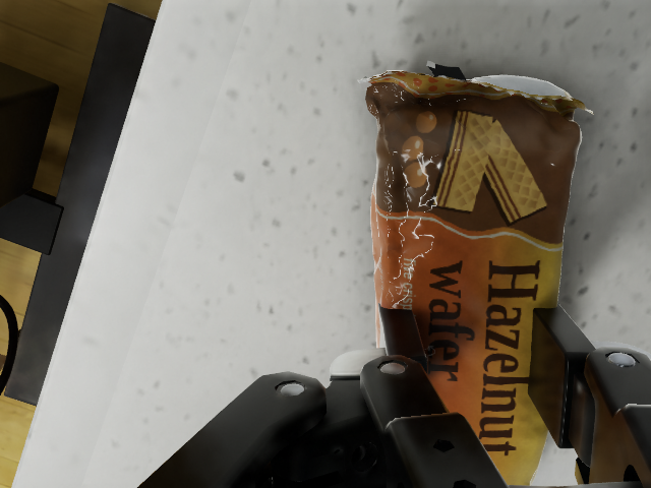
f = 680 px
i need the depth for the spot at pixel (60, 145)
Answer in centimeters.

103.1 centimeters

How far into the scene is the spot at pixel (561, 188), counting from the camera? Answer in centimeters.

14.4 centimeters

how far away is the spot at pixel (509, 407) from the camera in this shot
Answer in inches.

6.3 inches

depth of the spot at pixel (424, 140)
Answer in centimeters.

14.4 centimeters

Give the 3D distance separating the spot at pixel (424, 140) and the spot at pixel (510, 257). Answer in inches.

1.2 inches

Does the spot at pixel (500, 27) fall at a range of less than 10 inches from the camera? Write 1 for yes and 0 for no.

1

